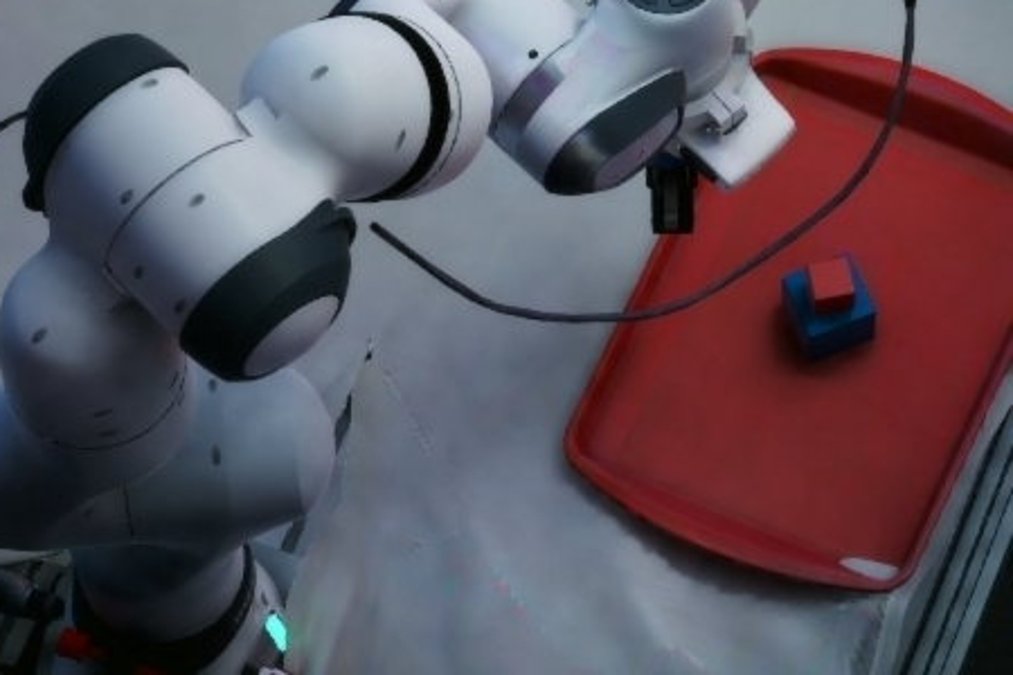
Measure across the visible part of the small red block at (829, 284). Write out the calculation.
Physical size ≈ 3.8 cm
Opposite edges: (825, 259), (835, 312)
Apparent size = sqrt((835 - 825)^2 + (312 - 259)^2) = 54 px
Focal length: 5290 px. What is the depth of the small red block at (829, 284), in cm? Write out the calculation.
Distance from the camera = focal length * physical size / apparent size = 5290 * 3.8 / 54 = 372.3 cm
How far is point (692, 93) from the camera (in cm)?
337.3
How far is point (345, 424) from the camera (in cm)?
370.6
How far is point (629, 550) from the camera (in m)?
3.63
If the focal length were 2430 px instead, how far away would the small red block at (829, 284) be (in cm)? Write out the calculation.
Distance from the camera = focal length * physical size / apparent size = 2430 * 3.8 / 54 = 171.0 cm
